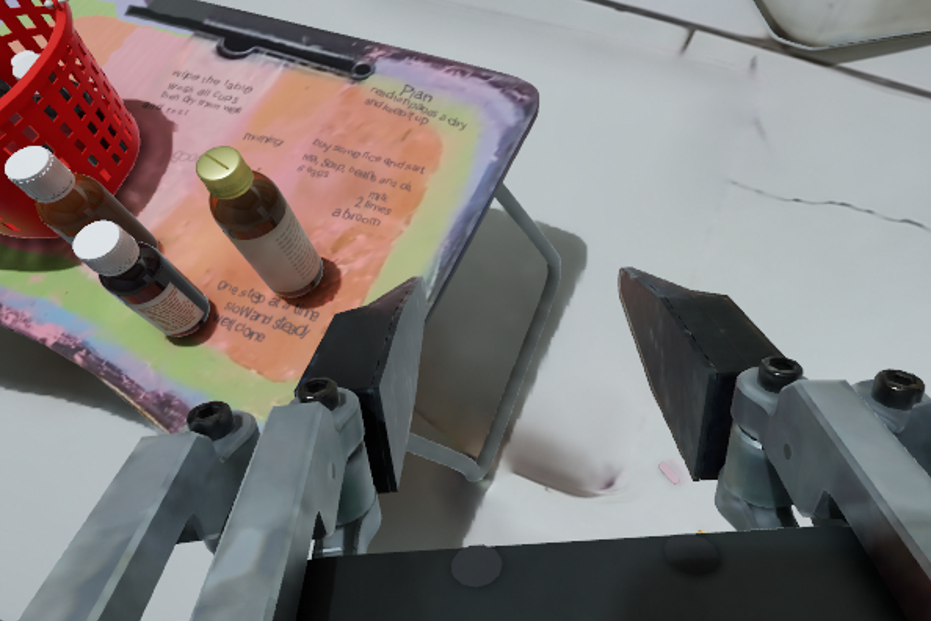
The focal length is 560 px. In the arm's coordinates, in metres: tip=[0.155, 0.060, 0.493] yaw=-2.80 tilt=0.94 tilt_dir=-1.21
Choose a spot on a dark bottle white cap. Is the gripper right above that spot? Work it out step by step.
Dark bottle white cap: at (160, 278)
Where the gripper would land: (526, 531)
Gap right in the image ≈ -0.251 m
Gap up in the image ≈ 0.149 m
Image right, in the arm's axes = (cos(yaw), sin(yaw)) = (cos(-2.80), sin(-2.80)) = (-0.942, -0.335)
Image up, in the arm's axes = (-sin(yaw), cos(yaw)) = (0.335, -0.942)
Move = gap right × image right + gap up × image up = -0.251 × (-0.942, -0.335) + 0.149 × (0.335, -0.942) = (0.286, -0.056) m
New position = tip + move = (0.155, 0.060) + (0.286, -0.056) = (0.441, 0.004) m
Length of the move = √(0.286² + (-0.056)²) = 0.291 m
Lined up (within 0.02 m)? 0.291 ≥ 0.02, so no
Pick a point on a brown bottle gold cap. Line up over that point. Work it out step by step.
Brown bottle gold cap: at (260, 243)
Where the gripper would land: (526, 531)
Gap right in the image ≈ -0.175 m
Gap up in the image ≈ 0.164 m
Image right, in the arm's axes = (cos(yaw), sin(yaw)) = (cos(-2.80), sin(-2.80)) = (-0.942, -0.335)
Image up, in the arm's axes = (-sin(yaw), cos(yaw)) = (0.335, -0.942)
Move = gap right × image right + gap up × image up = -0.175 × (-0.942, -0.335) + 0.164 × (0.335, -0.942) = (0.220, -0.096) m
New position = tip + move = (0.155, 0.060) + (0.220, -0.096) = (0.375, -0.036) m
Length of the move = √(0.220² + (-0.096)²) = 0.240 m
Lined up before the move (within 0.02 m)? 0.240 ≥ 0.02, so no
